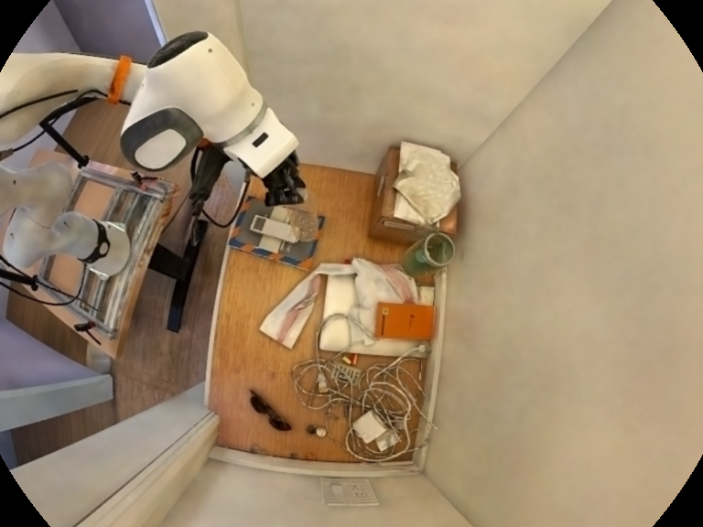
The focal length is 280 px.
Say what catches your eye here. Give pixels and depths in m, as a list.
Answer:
- white cloth bag (297, 312): 0.710 m
- orange box (397, 318): 0.722 m
- green glass jar (413, 262): 0.704 m
- book (275, 258): 0.712 m
- white remote (265, 224): 0.711 m
- brown cardboard box (383, 214): 0.642 m

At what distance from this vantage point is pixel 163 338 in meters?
1.274

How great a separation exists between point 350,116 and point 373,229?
0.978 ft

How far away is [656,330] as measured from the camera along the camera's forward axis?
163 millimetres

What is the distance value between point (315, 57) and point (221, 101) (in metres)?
0.315

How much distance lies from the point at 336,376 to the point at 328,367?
0.033 meters

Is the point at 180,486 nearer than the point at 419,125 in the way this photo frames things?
Yes

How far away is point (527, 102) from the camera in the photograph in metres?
0.429

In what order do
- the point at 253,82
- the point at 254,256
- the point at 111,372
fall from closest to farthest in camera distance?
the point at 253,82, the point at 254,256, the point at 111,372

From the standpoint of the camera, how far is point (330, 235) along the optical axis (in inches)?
30.90

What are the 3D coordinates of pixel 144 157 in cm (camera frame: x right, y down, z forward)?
(-23.9, -12.2, 23.8)

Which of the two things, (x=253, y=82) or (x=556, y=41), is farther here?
(x=253, y=82)

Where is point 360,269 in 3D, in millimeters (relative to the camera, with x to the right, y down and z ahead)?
(23, 16, 731)

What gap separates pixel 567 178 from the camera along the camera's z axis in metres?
0.337

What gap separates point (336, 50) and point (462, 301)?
0.629 metres

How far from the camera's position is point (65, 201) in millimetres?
352

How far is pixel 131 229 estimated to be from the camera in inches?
27.38

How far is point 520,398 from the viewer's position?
373mm
